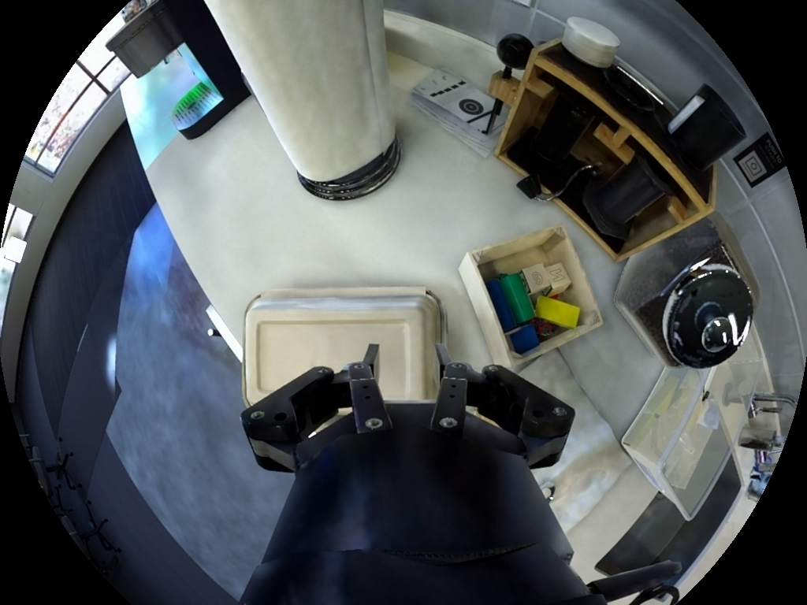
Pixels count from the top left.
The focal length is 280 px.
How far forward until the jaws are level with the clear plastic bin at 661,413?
33 millimeters from the fingertips.

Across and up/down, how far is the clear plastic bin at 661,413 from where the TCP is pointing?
357 millimeters right and 128 millimeters down, then it's aligned.

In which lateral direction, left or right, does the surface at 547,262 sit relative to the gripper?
Hmm, right.

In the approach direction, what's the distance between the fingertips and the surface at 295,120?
76 millimeters ahead.

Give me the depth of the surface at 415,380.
Roughly 259 millimeters.

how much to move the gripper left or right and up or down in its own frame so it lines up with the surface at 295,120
To center the surface at 295,120 on the tool axis, the gripper moves 109 millimeters left and 206 millimeters up.

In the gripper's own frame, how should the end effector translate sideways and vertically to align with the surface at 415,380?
The sideways and vertical offset from the gripper's axis to the surface at 415,380 is 9 millimeters right and 50 millimeters down.

